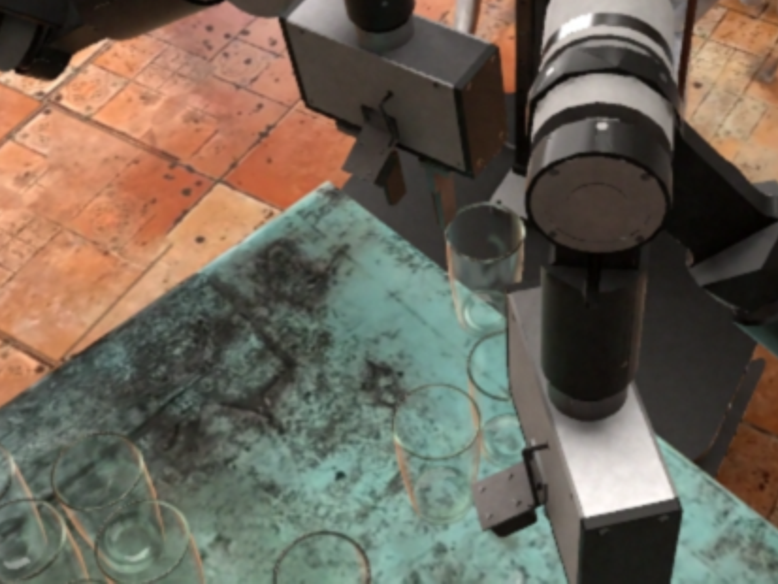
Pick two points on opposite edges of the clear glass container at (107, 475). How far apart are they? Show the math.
Real size ≈ 6.4 cm
Edge pixels: (64, 509), (139, 450)
Size in pixels = √((139 - 64)² + (509 - 450)²) = 95 px
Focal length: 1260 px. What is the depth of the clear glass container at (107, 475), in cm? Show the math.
Depth = focal length · real size / size in pixels = 1260 · 6.4 / 95 = 84.9 cm
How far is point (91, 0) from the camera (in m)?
0.80
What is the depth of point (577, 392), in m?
0.54
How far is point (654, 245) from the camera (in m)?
1.44
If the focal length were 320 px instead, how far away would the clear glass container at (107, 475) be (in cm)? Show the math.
Depth = focal length · real size / size in pixels = 320 · 6.4 / 95 = 21.6 cm
